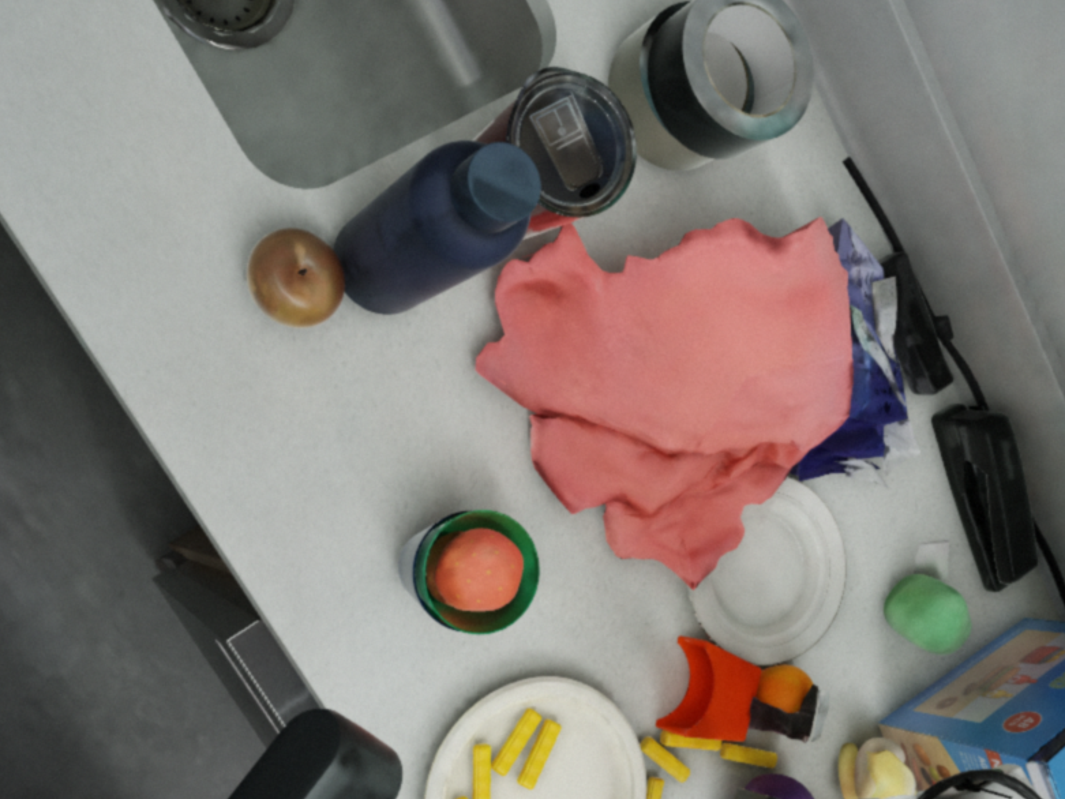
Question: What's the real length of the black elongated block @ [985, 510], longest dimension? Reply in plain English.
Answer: Somewhere around 16.1 cm.

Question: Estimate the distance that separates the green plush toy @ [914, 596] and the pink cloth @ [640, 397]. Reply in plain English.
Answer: 33.2 cm

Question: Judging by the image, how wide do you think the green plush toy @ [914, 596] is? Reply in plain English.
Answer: 7.9 cm or so.

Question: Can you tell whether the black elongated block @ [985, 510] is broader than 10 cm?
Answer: No.

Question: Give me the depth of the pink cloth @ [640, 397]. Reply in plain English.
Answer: It's 81.0 cm away.

